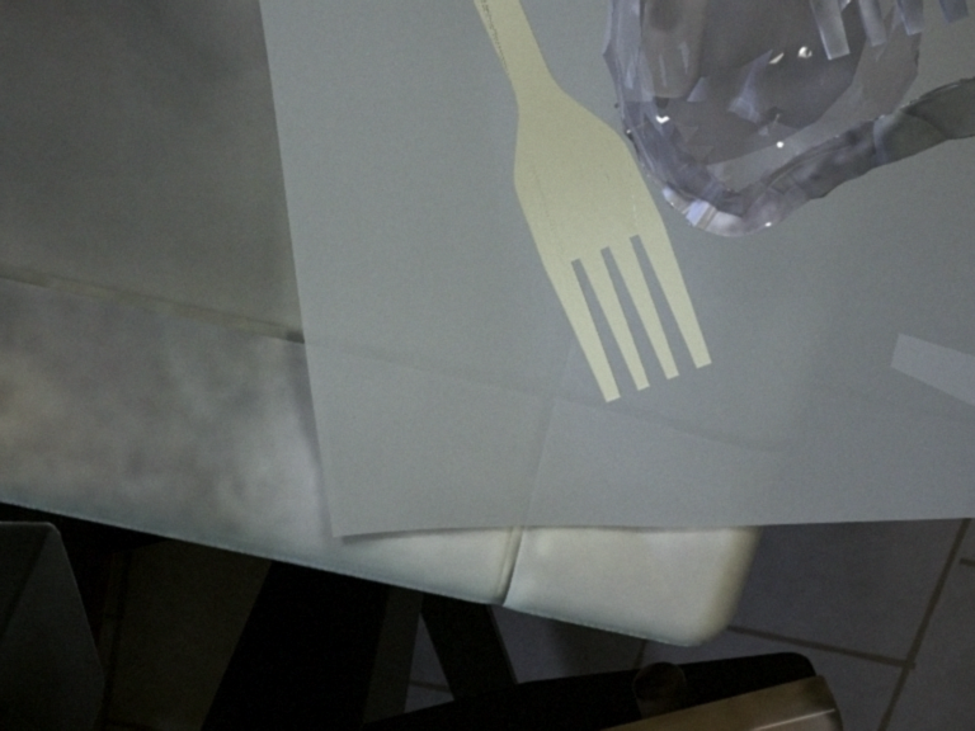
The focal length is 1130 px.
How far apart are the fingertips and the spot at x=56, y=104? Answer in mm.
168 mm
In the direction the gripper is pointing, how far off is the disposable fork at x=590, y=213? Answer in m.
0.12 m
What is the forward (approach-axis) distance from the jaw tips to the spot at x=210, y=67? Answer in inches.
6 in
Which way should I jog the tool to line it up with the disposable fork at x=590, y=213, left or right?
Right
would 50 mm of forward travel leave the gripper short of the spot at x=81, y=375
Yes
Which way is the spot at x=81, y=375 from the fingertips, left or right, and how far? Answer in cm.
9 cm left
